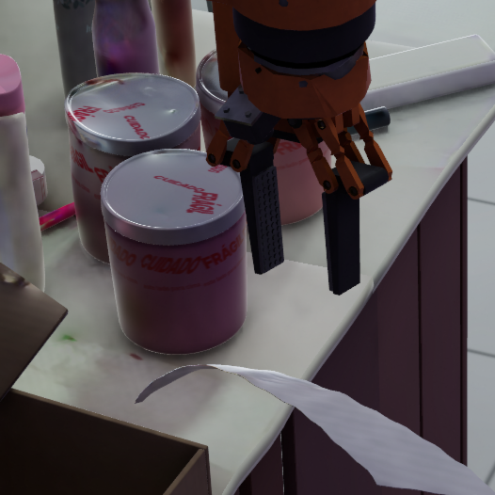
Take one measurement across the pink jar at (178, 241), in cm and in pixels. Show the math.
Real size ≈ 14.4 cm
Edges: (164, 148), (195, 352)
Size in pixels = sqrt((195 - 164)^2 + (352 - 148)^2) = 206 px
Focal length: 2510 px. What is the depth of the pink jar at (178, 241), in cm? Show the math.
Distance = focal length * real size / size in pixels = 2510 * 14.4 / 206 = 175.5 cm
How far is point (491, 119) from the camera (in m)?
1.997
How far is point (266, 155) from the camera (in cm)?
148.7
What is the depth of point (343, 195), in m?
1.446
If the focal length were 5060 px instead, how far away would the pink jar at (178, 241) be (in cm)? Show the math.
Distance = focal length * real size / size in pixels = 5060 * 14.4 / 206 = 353.7 cm
